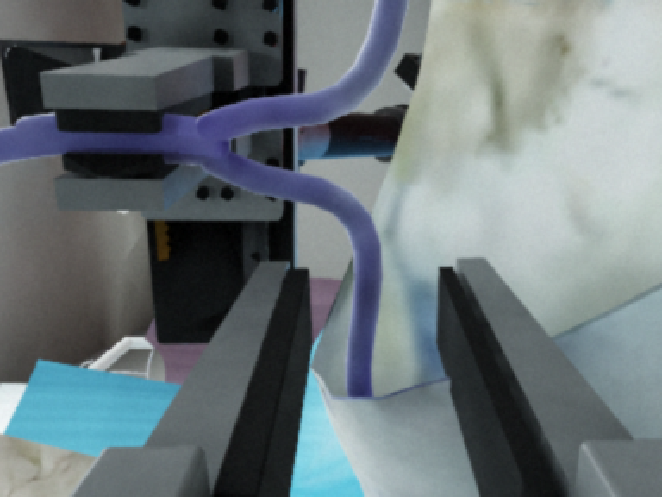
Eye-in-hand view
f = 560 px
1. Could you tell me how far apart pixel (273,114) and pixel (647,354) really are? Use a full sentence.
Pixel (647,354) lies at a distance from pixel (273,114) of about 0.054 metres.
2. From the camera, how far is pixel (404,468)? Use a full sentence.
The camera depth at pixel (404,468) is 0.076 metres.
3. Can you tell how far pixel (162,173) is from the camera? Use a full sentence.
The range from the camera to pixel (162,173) is 0.077 metres.
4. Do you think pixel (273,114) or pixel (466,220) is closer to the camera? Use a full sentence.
Of pixel (273,114) and pixel (466,220), nearest the camera position is pixel (273,114).
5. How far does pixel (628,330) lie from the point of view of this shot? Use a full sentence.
As far as I can tell, pixel (628,330) is 0.061 metres from the camera.
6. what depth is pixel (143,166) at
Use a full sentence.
From the lens, pixel (143,166) is about 0.073 metres away.
